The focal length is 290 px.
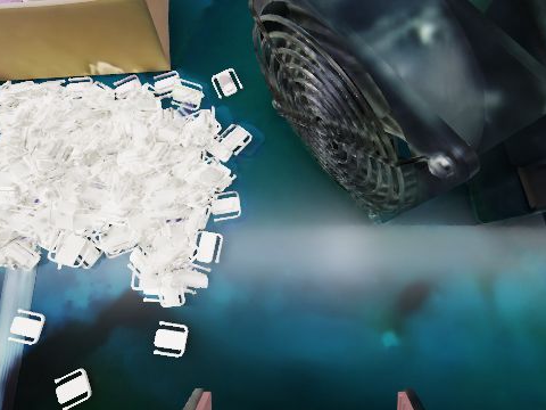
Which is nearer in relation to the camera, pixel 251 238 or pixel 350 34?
pixel 350 34

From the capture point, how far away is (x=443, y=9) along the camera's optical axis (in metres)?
0.09

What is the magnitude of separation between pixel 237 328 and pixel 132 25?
0.22 meters

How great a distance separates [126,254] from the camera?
215mm

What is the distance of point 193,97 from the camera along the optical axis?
0.733ft

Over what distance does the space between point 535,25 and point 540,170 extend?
2.71 inches

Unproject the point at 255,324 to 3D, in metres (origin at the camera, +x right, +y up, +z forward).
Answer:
(-0.010, -0.079, 0.193)

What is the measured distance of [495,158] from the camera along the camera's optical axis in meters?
0.15

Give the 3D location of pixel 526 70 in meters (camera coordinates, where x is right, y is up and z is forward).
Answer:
(0.076, 0.040, 0.078)

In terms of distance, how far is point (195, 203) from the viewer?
195 mm

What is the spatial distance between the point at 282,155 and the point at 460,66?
0.13 m

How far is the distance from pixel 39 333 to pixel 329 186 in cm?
22.0

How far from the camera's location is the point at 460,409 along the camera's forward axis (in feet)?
0.54

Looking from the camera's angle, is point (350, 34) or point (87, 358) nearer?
point (350, 34)

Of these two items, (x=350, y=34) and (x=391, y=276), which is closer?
(x=350, y=34)

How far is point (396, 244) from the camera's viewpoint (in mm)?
188

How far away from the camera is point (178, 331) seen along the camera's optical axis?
0.20 meters

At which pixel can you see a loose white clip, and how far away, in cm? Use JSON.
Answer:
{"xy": [228, 90], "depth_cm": 22.3}

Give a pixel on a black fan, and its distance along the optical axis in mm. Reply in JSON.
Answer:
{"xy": [366, 91], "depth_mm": 120}
